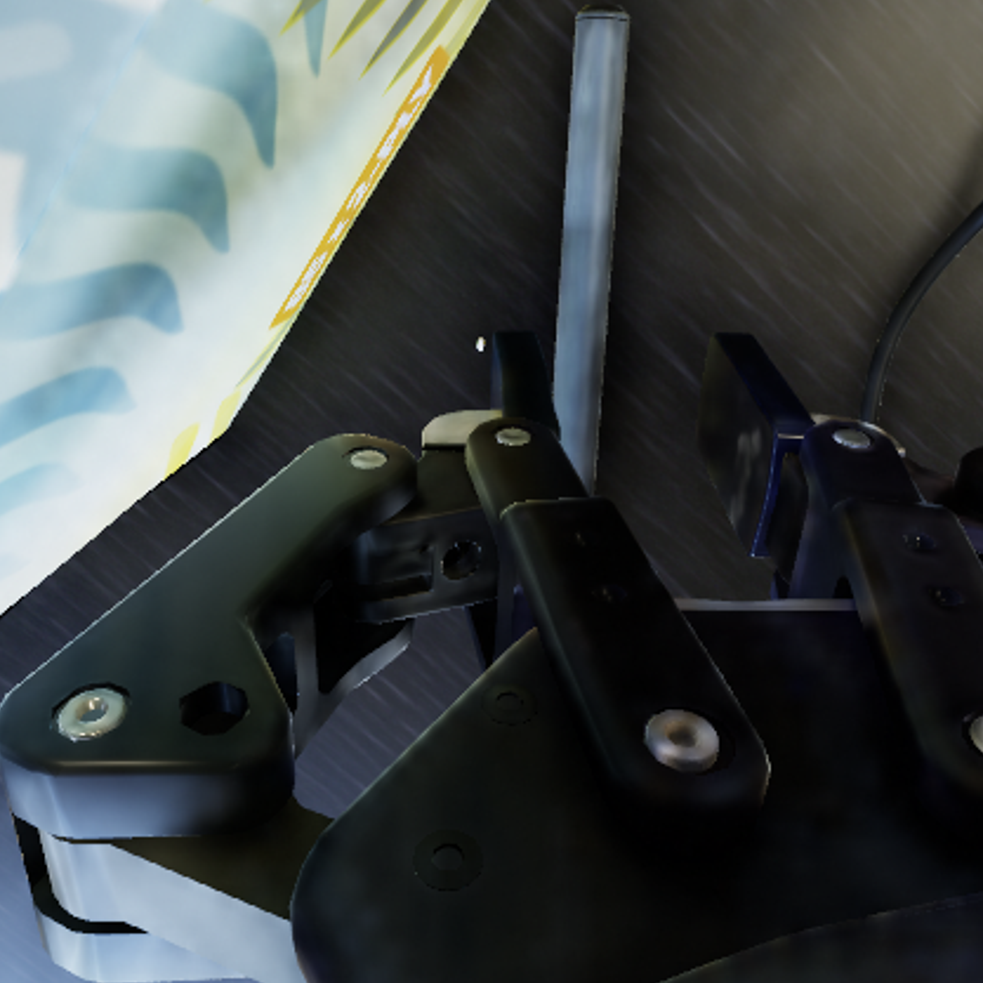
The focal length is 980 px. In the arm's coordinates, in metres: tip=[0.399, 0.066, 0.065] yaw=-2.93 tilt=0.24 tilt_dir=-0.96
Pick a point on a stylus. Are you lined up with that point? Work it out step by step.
Stylus: at (583, 220)
Going straight down, the gripper lands at: (609, 362)
Error right in the picture: about -0.006 m
Error up in the picture: about 0.027 m
Picture right, in the arm's axes = (cos(yaw), sin(yaw)) = (cos(-2.93), sin(-2.93)) = (-0.978, -0.210)
Picture up, in the arm's axes = (-sin(yaw), cos(yaw)) = (0.210, -0.978)
Move = error right * picture right + error up * picture up = -0.006 * (-0.978, -0.210) + 0.027 * (0.210, -0.978) = (0.012, -0.025) m
Target = tip + move = (0.399, 0.066) + (0.012, -0.025) = (0.411, 0.041) m
Length of the move = sqrt(0.012^2 + (-0.025)^2) = 0.028 m
Lined up (within 0.02 m)? 0.028 >= 0.02, so no
